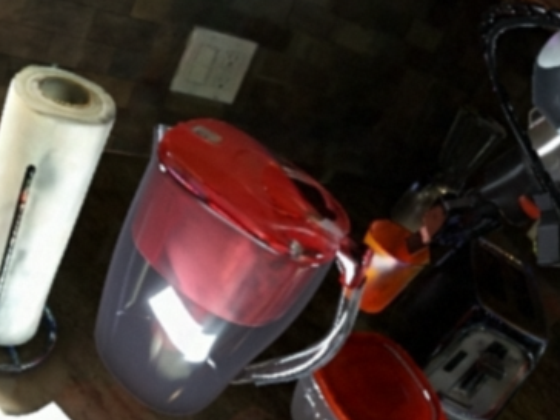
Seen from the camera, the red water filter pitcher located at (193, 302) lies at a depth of 18.7 in.
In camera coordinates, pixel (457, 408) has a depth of 28.3 in.
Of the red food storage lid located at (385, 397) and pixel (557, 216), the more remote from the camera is the red food storage lid located at (385, 397).
